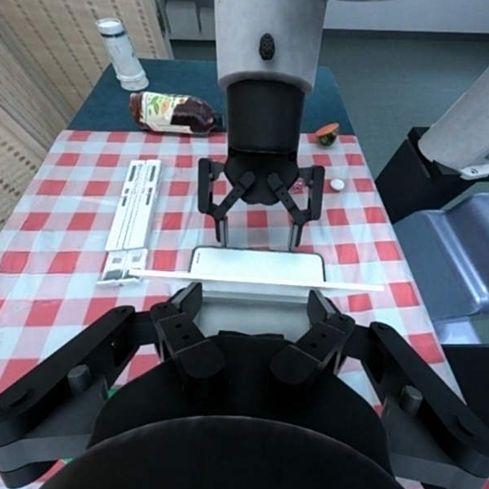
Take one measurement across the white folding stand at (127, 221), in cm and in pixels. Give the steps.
Actual span ≈ 6.4 cm
Opposite edges: (114, 218), (150, 228)
Apparent span = √((150 - 114)² + (228 - 218)²) = 37 px
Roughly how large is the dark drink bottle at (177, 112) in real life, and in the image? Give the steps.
Actual span ≈ 18.0 cm
Opposite edges: (130, 110), (213, 115)
Apparent span = √((213 - 130)² + (115 - 110)²) = 83 px
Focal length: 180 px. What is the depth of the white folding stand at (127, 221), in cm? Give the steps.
Distance = focal length · actual span / apparent span = 180 · 6.4 / 37 = 31.1 cm
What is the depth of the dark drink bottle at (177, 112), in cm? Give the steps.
Distance = focal length · actual span / apparent span = 180 · 18.0 / 83 = 39.0 cm
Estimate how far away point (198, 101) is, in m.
0.40
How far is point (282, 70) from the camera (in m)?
0.14
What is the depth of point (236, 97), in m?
0.15
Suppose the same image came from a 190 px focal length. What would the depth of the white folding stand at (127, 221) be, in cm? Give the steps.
Distance = focal length · actual span / apparent span = 190 · 6.4 / 37 = 32.9 cm
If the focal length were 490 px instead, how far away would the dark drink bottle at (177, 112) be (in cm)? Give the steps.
Distance = focal length · actual span / apparent span = 490 · 18.0 / 83 = 106.3 cm
